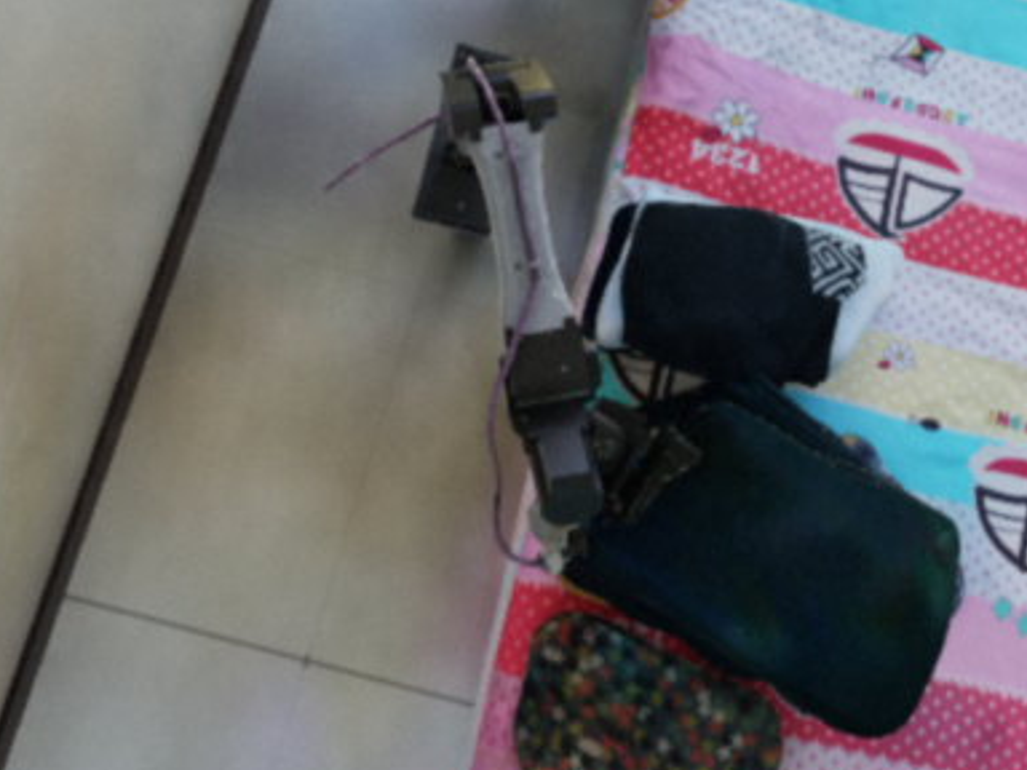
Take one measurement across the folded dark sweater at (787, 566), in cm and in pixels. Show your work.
True size ≈ 24.2 cm
Opposite edges: (728, 657), (855, 465)
Size in pixels = √((855 − 728)² + (657 − 465)²) = 230 px
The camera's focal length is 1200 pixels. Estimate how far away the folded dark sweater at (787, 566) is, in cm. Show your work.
Depth = focal length × true size / size in pixels = 1200 × 24.2 / 230 = 126.3 cm
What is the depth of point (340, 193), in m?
1.970
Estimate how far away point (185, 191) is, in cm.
187.3
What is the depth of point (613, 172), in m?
1.527
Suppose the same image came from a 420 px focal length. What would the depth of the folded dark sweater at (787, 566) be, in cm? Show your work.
Depth = focal length × true size / size in pixels = 420 × 24.2 / 230 = 44.2 cm
